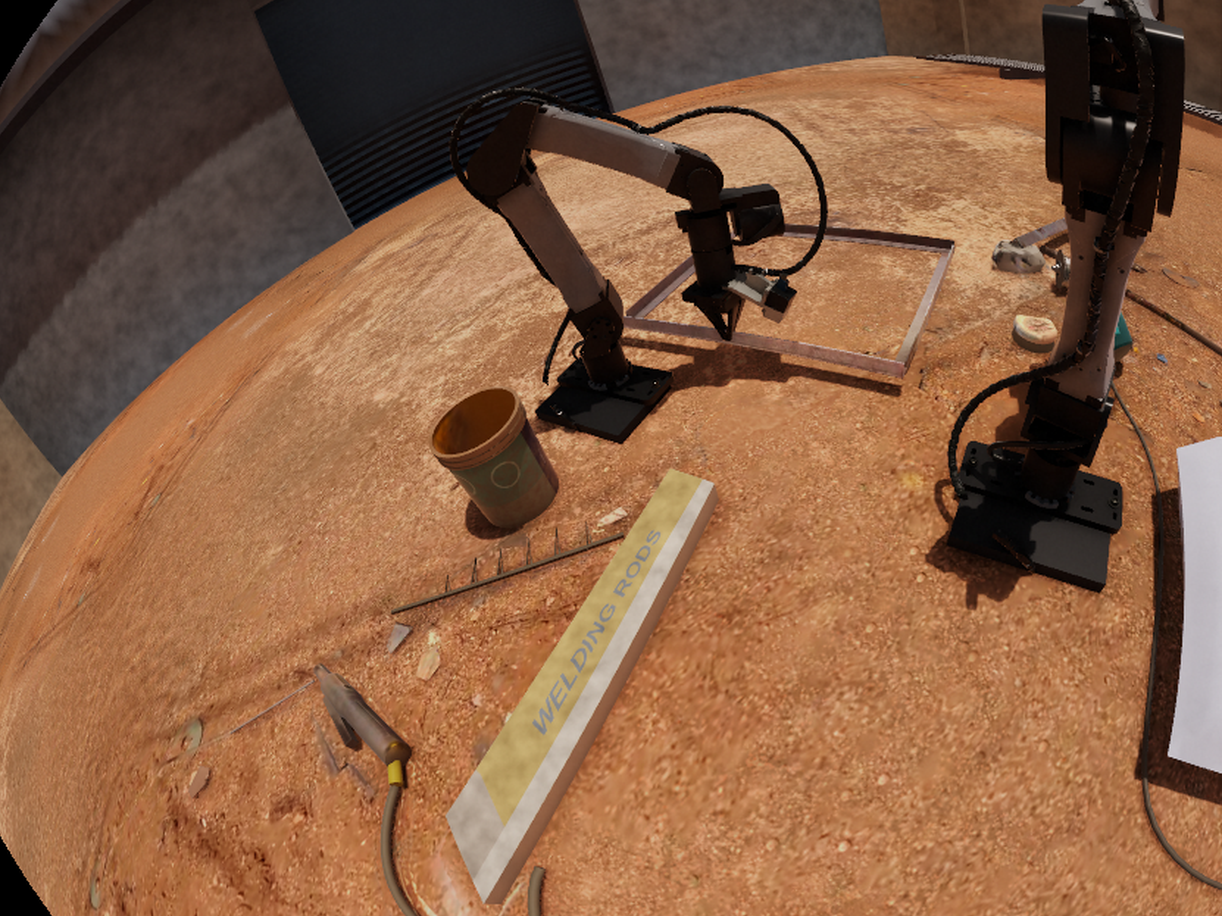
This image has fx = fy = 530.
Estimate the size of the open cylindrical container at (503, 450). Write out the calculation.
Physical size ≈ 18.8 cm
Edges: (459, 399), (537, 517)
Size in pixels = sqrt((537 - 459)^2 + (517 - 399)^2) = 141 px
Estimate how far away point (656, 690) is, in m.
0.467
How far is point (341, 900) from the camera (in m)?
0.343
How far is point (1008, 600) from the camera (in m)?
0.421
